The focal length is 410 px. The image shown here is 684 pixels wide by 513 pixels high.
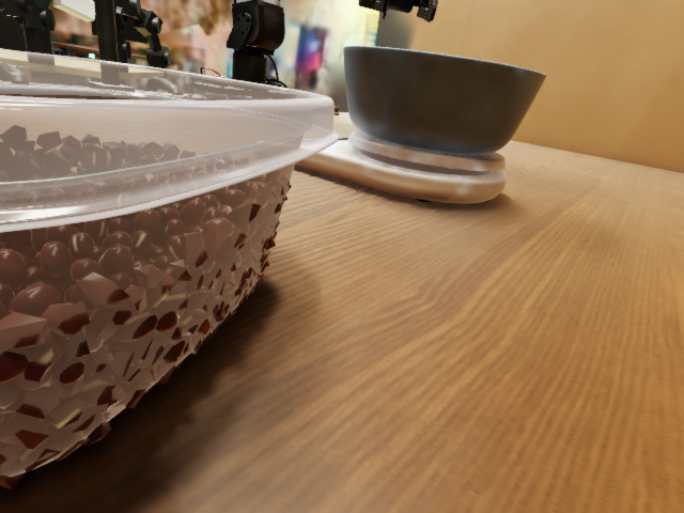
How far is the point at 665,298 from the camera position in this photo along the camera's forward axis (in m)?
0.217

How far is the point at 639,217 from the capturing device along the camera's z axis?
39.4cm

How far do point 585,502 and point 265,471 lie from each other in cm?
7.5

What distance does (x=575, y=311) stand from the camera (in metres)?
0.189

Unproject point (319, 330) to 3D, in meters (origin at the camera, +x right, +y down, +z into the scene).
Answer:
(-0.008, 0.026, 0.146)

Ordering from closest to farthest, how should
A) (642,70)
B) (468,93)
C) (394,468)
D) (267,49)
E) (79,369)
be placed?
(79,369) < (394,468) < (468,93) < (267,49) < (642,70)

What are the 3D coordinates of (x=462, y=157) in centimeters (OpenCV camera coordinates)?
(9.4, -7.7, 31.9)

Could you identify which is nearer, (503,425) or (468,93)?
(503,425)

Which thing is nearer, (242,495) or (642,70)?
(242,495)

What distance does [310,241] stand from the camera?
223mm

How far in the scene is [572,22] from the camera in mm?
865

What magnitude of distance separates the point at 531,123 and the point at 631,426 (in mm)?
982

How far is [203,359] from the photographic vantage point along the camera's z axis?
0.124m

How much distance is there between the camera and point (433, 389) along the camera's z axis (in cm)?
12.6

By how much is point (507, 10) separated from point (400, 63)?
0.833m

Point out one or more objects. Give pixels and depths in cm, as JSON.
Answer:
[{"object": "clear plastic container", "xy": [127, 199], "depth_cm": 5.4}]

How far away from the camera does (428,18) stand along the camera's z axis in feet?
1.579

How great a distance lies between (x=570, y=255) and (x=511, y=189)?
0.621ft
